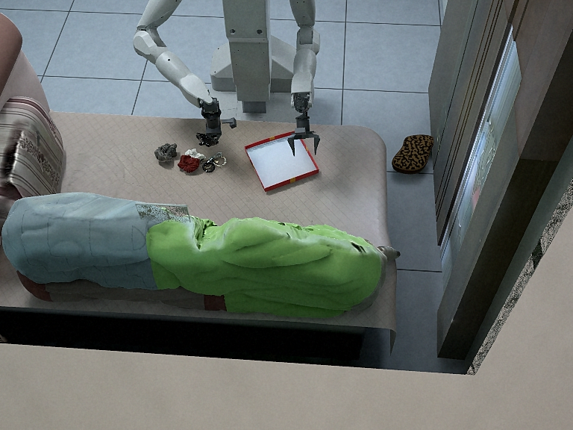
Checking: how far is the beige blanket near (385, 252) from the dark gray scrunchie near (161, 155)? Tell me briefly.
About 1.13 m apart.
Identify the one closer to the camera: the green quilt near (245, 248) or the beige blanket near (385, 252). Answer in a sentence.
The closer one is the green quilt.
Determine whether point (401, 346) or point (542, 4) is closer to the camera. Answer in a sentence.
It's point (542, 4).
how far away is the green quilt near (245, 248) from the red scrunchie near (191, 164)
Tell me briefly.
Roughly 0.90 m.
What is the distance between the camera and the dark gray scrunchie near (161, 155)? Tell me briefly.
3.09 m.
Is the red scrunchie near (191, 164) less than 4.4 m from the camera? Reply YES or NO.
YES.
